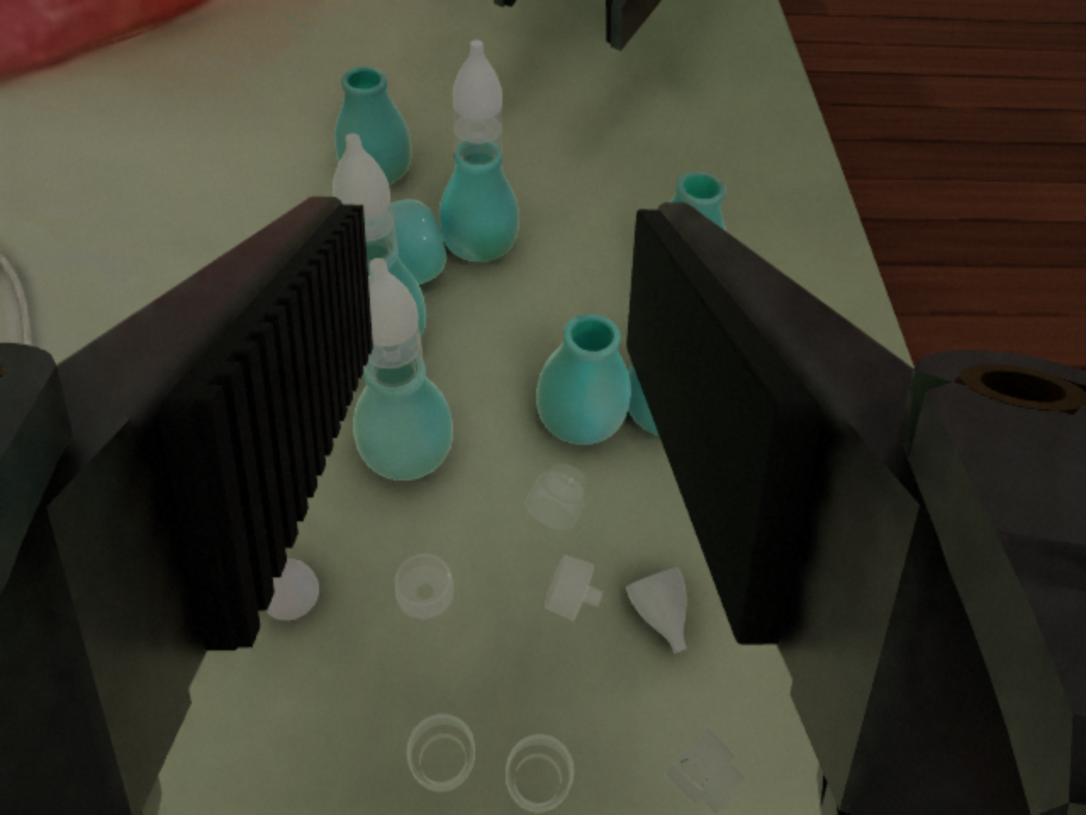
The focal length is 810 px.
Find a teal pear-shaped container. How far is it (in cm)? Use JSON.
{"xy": [599, 387], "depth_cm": 29.5}
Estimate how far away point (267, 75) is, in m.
0.454
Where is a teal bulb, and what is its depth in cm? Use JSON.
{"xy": [475, 233], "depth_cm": 35.7}
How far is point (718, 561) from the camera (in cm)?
6.7
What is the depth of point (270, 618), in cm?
27.7
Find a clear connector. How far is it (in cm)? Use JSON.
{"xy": [699, 781], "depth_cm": 23.8}
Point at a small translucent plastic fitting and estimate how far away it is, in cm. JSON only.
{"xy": [574, 578], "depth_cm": 27.0}
